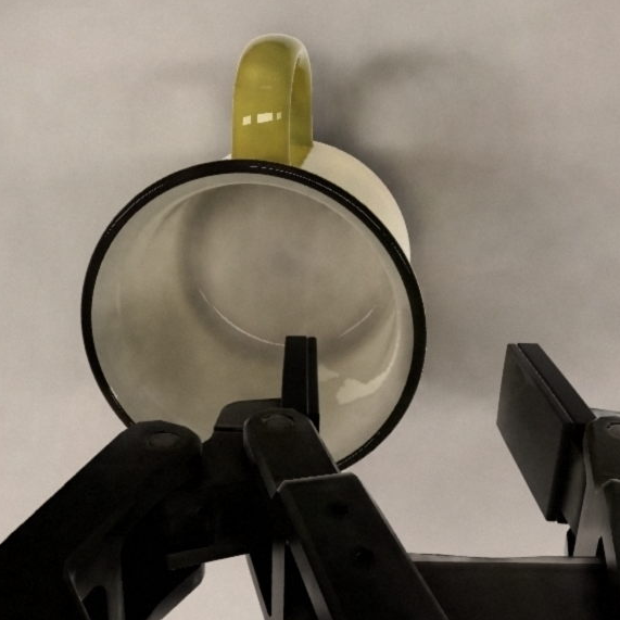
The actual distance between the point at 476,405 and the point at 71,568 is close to 22.5 centimeters.
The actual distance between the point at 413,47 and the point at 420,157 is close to 3.8 centimeters.
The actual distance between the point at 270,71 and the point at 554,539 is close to 22.8 centimeters.
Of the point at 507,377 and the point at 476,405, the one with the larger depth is the point at 476,405.
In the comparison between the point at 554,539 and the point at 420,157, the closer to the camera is the point at 420,157.
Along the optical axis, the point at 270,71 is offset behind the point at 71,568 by 10.0 centimeters.
